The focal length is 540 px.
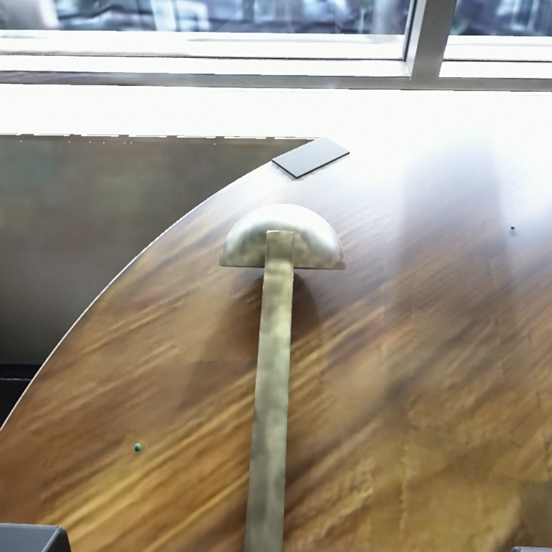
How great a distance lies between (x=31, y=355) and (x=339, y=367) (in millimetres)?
1070

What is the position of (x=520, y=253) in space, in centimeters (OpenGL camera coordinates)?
(14.2, 1.3, -31.6)

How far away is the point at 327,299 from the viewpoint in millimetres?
288

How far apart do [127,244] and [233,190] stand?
0.61 metres

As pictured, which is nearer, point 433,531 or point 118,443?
point 433,531

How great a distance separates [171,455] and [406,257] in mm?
169

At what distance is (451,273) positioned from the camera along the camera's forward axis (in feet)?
1.00

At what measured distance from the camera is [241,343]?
267mm

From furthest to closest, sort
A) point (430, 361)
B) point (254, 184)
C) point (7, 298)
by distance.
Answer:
point (7, 298) > point (254, 184) > point (430, 361)

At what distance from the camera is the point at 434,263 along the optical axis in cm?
30.9

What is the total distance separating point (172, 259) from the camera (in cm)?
30.7

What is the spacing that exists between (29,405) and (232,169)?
0.61m

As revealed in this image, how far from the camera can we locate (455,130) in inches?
16.11

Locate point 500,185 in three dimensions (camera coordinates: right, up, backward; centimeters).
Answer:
(15.0, 6.1, -36.2)

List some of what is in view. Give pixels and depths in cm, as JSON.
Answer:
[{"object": "silver serving spoon", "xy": [301, 231], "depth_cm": 24.6}]

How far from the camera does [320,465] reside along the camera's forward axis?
0.22 m

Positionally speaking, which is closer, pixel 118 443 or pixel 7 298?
pixel 118 443

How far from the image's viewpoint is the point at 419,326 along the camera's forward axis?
0.28m
